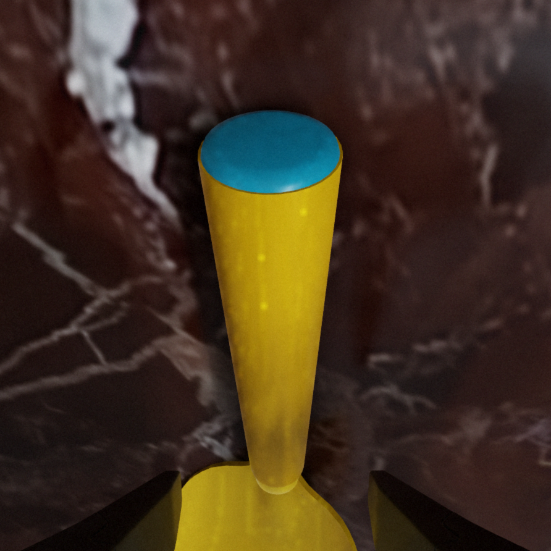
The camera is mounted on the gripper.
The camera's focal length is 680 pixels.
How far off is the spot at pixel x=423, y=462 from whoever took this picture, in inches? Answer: 8.3 inches
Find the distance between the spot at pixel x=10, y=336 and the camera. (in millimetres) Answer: 176 millimetres
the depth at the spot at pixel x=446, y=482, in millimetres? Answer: 217 millimetres
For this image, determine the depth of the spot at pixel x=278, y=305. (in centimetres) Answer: 13.5 centimetres
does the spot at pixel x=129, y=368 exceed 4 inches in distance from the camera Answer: yes
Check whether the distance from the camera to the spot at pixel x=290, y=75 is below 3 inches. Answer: no
